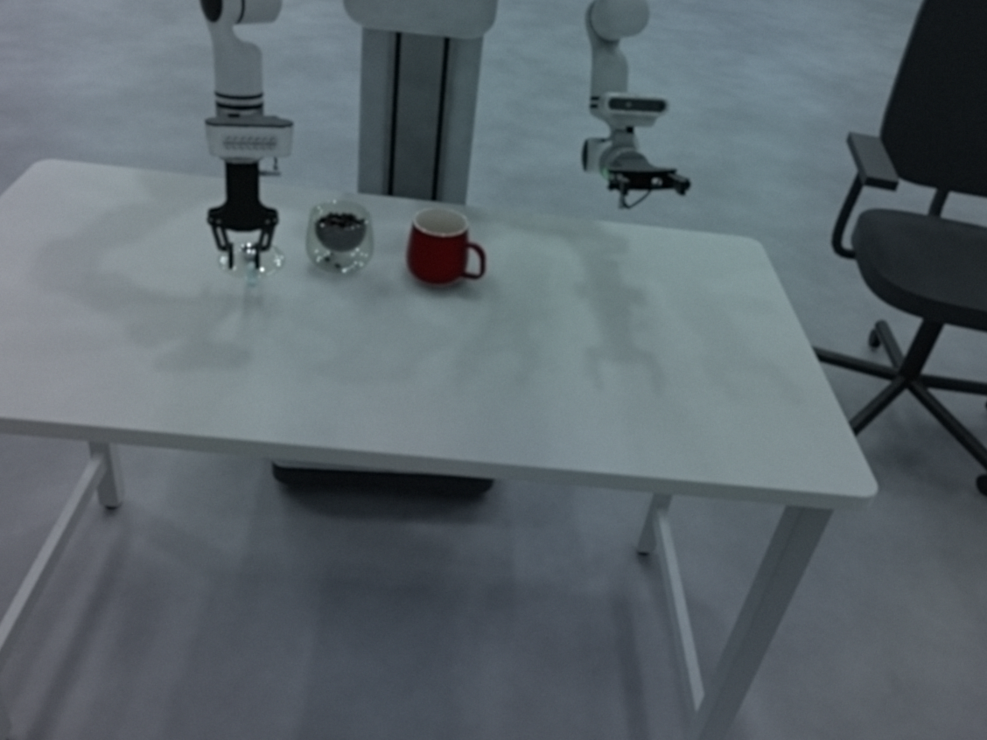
The physical width of the glass at pixel (x=344, y=259) comes out to 0.10 m.
The true width of the red cup at pixel (x=435, y=232) is 0.11 m.
Looking through the camera, the red cup at pixel (x=435, y=232) is about 1.31 m away.
The direct distance between the red cup at pixel (x=435, y=232) and the glass at pixel (x=344, y=259) works out to 0.15 m.
